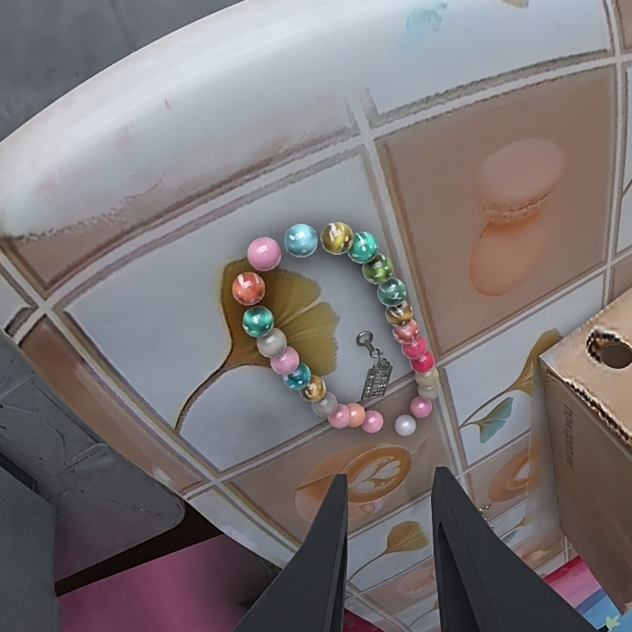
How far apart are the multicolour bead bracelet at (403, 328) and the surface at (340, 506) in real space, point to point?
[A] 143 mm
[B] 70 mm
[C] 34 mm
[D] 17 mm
[B] 70 mm
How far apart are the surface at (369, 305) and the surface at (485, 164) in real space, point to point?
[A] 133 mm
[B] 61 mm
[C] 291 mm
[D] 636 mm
[B] 61 mm
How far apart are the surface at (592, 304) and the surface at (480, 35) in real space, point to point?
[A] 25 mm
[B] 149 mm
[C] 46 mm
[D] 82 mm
[B] 149 mm
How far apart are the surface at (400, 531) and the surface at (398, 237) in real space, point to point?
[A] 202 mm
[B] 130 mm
[A] 202 mm
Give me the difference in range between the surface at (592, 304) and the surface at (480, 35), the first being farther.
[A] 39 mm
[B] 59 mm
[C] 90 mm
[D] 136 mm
[C] 90 mm
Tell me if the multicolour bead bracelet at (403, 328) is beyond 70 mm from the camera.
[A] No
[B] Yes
[B] Yes
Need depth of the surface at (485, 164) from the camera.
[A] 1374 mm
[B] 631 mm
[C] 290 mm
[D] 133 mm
[D] 133 mm
